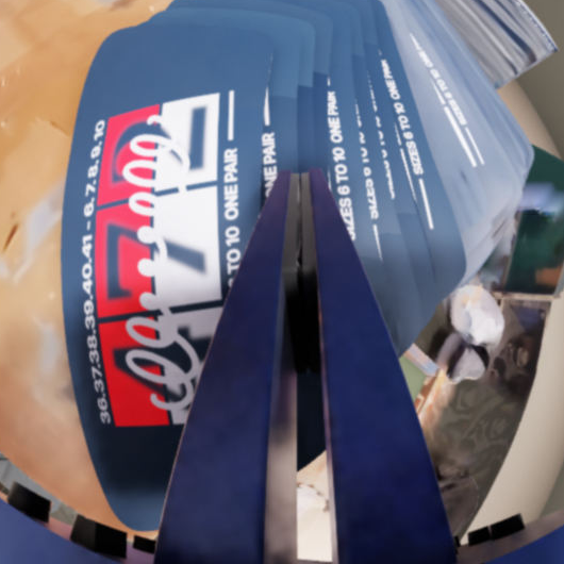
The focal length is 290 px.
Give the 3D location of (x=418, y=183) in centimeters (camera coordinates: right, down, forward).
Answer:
(6.1, -4.5, 11.7)

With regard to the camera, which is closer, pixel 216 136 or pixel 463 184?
pixel 216 136

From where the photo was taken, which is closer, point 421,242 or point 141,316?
point 141,316

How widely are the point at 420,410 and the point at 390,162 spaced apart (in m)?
0.583

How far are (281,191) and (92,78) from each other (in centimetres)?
11.2

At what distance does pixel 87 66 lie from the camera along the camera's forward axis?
0.318 ft

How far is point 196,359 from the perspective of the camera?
0.090m

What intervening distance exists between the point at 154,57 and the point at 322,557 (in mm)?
680

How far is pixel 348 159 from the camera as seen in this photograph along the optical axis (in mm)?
106

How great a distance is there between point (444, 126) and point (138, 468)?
209mm

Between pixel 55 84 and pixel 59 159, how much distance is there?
4.7 centimetres

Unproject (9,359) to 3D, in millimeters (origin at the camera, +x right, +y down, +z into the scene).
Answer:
(-110, 30, 79)

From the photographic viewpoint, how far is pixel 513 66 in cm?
13.7

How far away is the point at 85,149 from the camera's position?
0.297 feet

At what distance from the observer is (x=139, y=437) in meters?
0.086

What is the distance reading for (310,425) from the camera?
0.093 m

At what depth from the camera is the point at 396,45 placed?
0.116 meters

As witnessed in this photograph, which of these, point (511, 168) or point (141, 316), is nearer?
point (141, 316)

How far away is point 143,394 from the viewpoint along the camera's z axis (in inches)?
3.46

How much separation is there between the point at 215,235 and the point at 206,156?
0.028 m

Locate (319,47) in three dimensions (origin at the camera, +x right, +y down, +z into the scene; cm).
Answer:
(1.5, -10.7, 10.4)
